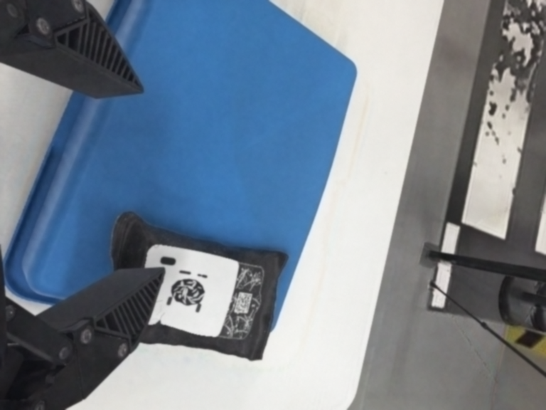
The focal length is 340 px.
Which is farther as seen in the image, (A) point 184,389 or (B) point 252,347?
(A) point 184,389

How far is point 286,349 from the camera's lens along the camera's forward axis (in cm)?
39.6

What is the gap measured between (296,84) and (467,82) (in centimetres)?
175.9

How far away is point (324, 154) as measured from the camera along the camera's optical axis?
31.3 centimetres

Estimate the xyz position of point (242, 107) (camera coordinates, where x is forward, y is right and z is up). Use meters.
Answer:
(0.274, -0.025, 0.078)

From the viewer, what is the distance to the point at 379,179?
17.83 inches

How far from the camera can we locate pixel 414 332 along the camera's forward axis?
5.226 ft

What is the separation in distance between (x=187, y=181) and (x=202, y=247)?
5.2 cm

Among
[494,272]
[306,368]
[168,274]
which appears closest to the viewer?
[168,274]

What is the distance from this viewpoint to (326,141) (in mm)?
314

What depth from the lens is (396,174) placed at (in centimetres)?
46.6

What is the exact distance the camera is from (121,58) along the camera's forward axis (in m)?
0.151

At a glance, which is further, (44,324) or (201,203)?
(201,203)

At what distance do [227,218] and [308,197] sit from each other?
78 millimetres

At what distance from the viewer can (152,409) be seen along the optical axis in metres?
0.330

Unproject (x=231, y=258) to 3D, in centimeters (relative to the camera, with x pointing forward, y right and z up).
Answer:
(25.1, -3.1, -3.9)

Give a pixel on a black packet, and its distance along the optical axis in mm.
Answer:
[196, 283], 232 mm

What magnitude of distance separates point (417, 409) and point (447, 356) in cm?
29.5
